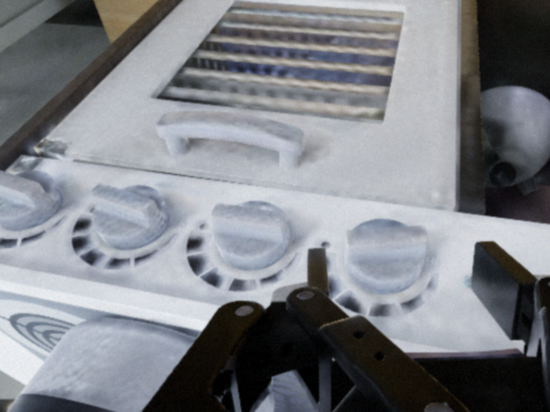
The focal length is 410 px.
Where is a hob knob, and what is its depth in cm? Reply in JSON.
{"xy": [377, 255], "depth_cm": 19.6}
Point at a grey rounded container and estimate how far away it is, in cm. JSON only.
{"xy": [528, 116], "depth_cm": 46.1}
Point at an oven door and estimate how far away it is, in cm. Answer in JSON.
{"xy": [258, 45], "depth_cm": 38.5}
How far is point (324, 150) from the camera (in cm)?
27.7
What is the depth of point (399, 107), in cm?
30.6
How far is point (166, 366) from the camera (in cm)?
17.3
